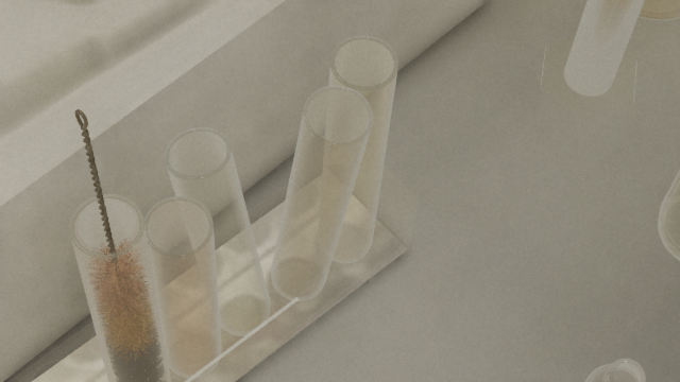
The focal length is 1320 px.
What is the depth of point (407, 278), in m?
0.74
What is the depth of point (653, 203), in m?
0.77
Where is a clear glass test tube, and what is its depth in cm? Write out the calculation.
Pixel: (333, 142)
Endpoints: (291, 169), (354, 182)
Size in pixels = √((354 - 291)² + (182 - 169)²) = 64 px
Physical size ≈ 3.0 cm
Distance = focal length · physical size / size in pixels = 1320 · 3.0 / 64 = 61.9 cm
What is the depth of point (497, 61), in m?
0.82
